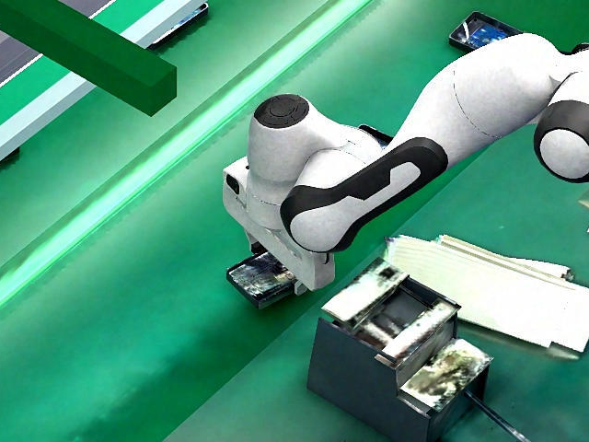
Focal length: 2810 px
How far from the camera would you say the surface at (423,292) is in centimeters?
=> 361 centimeters
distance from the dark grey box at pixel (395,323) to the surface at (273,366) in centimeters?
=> 20 centimeters
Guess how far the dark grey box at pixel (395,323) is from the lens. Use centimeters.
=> 359 centimeters
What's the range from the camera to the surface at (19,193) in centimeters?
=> 393 centimeters
